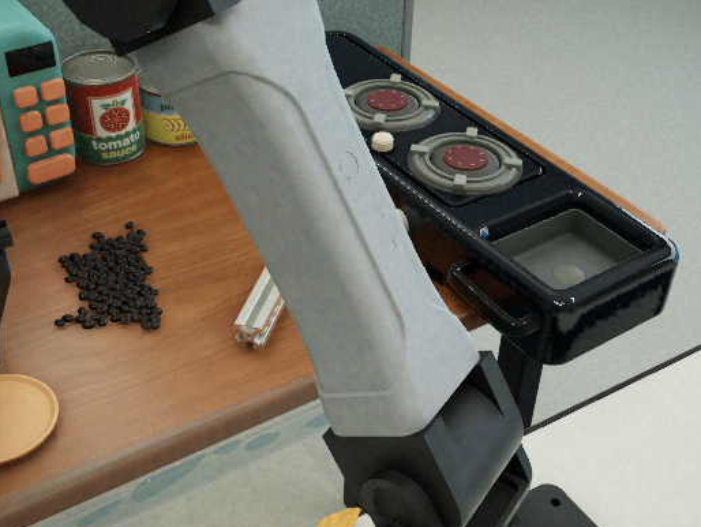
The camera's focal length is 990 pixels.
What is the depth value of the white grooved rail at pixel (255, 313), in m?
0.718
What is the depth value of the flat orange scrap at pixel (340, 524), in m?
0.576
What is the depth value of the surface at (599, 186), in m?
0.895
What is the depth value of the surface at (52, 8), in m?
0.891
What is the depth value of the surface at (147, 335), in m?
0.723
